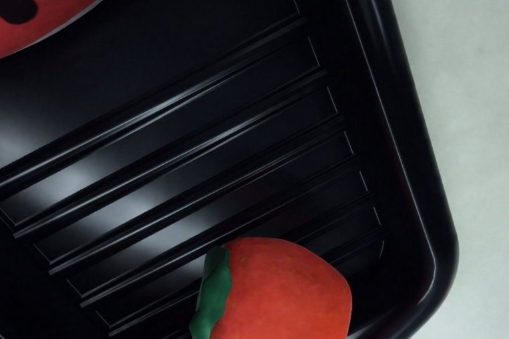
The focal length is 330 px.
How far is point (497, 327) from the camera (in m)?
0.184
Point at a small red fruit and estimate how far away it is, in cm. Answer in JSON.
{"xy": [252, 323], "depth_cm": 9.2}
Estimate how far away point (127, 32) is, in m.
0.102
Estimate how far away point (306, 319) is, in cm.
9.6
